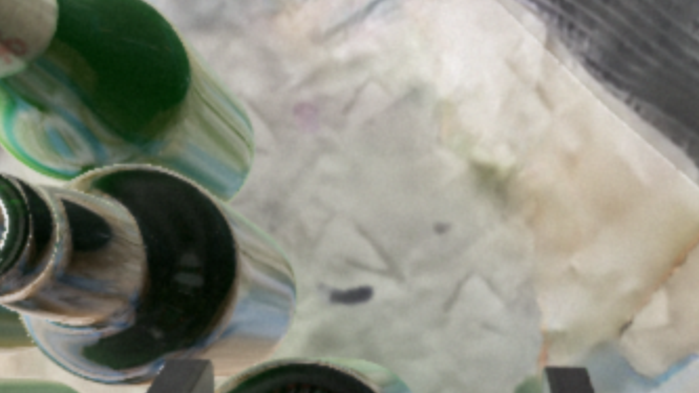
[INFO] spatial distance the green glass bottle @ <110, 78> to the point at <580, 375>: 20.0 centimetres.
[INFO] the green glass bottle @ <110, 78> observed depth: 30.7 centimetres.
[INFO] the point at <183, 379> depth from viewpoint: 15.3 centimetres.
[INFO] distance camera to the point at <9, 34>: 26.0 centimetres.
